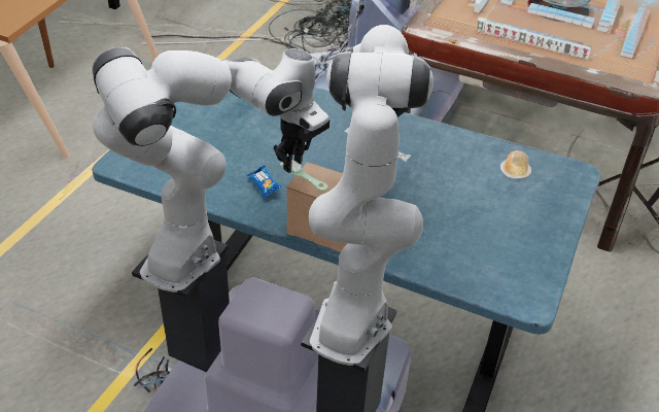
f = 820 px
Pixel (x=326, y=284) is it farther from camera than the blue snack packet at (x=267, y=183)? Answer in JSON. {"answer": true}
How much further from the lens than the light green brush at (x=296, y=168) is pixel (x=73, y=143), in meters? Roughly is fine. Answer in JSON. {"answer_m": 1.6}
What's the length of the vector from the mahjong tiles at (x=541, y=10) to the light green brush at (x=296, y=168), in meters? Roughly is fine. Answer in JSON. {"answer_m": 1.6}
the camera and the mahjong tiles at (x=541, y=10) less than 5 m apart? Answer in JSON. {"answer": true}
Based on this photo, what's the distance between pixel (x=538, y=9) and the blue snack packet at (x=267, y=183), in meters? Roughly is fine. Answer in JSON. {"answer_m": 1.5}
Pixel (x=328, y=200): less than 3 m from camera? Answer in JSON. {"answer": true}
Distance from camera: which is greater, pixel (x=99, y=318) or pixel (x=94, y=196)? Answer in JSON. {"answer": "pixel (x=94, y=196)"}
